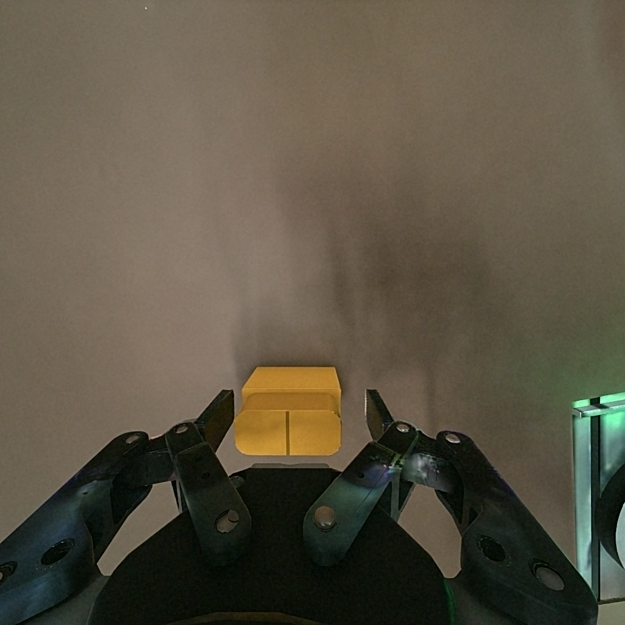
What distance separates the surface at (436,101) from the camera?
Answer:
About 153 mm.
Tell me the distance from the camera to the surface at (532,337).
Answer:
About 174 mm.
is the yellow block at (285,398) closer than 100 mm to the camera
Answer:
No.
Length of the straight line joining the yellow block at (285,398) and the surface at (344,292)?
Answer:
About 85 mm.
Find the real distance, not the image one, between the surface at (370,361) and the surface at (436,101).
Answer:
About 186 mm.
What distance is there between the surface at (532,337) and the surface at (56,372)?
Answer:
About 375 mm.
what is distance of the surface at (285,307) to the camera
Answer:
About 173 mm.
